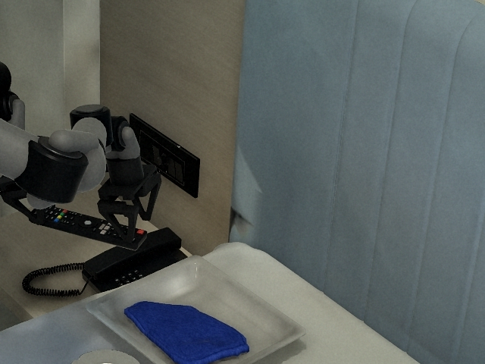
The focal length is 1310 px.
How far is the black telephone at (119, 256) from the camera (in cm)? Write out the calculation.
True span ≈ 19.6 cm
Edges: (85, 270), (177, 235)
Apparent span = √((177 - 85)² + (270 - 235)²) = 98 px
Depth = focal length × true span / apparent span = 1310 × 19.6 / 98 = 262.0 cm
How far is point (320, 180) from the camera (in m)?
2.166
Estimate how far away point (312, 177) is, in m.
2.181
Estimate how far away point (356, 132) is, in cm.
206.1
